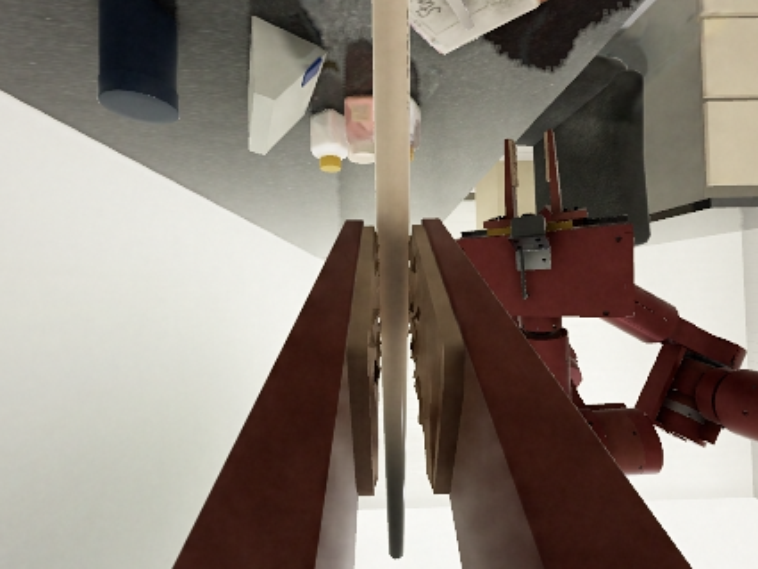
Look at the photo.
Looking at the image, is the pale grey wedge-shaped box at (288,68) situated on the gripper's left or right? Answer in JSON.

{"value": "left"}

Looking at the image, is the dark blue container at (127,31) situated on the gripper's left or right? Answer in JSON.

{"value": "left"}

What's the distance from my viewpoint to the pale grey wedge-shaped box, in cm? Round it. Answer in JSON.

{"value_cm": 30}

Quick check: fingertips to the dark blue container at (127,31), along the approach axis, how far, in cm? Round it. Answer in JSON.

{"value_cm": 25}

